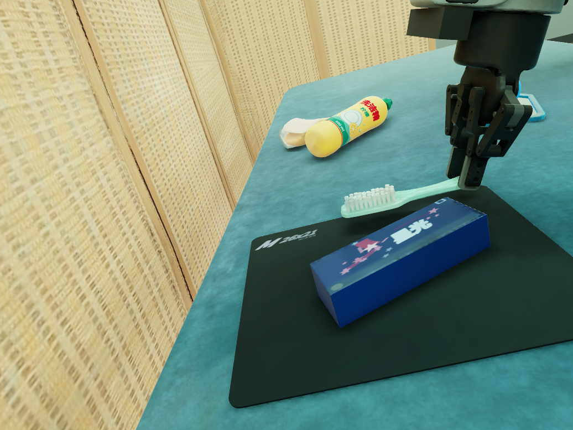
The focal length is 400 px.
[request] Work out how far the dark blue box at x=431, y=244 is from the mint green brush at x=374, y=206. Reply in plain English.
[reply] In the real scene, the dark blue box at x=431, y=244 and the mint green brush at x=374, y=206 are separated by 4.4 inches, point to point.
[request] Say the depth of the dark blue box at x=431, y=244. Reply in plain English.
[reply] The depth of the dark blue box at x=431, y=244 is 13.9 inches.
[request] camera to the surface at x=107, y=130 distance pls
Reply in plain English.
[reply] The distance from the camera to the surface at x=107, y=130 comes out to 21.3 inches.
[request] Which of these is closer to the viewer: the mint green brush at x=374, y=206 or the yellow bottle at x=344, y=123? Reply in plain English.
[reply] When the mint green brush at x=374, y=206 and the yellow bottle at x=344, y=123 are compared by distance to the camera, the closer is the mint green brush.
